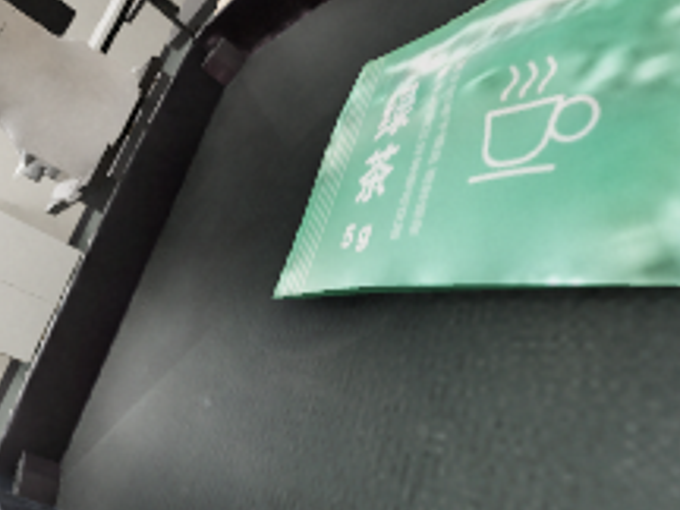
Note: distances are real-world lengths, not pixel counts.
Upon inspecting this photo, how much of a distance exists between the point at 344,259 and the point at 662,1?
0.267ft

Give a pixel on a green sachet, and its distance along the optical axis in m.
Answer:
(577, 149), 0.109 m

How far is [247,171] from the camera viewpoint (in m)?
0.22

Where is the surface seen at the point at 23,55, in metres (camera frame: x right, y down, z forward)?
(-0.316, -0.197, 0.423)

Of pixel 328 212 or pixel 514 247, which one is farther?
pixel 328 212

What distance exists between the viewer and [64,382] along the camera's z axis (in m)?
0.21

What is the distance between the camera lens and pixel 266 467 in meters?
0.12

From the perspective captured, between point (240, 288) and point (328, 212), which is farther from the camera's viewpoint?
point (240, 288)

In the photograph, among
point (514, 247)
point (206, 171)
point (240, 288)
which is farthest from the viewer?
point (206, 171)

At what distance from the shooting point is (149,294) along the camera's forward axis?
228mm

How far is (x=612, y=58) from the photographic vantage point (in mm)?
115

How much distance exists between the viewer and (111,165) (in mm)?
475

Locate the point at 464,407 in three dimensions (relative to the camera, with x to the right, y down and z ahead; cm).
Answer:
(2.1, 3.0, 10.1)

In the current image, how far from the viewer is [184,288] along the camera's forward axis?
207 millimetres

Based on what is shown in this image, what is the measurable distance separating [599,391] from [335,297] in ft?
0.23

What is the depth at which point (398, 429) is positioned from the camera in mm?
107

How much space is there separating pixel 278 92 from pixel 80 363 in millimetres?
166

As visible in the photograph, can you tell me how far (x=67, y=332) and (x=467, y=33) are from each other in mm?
205
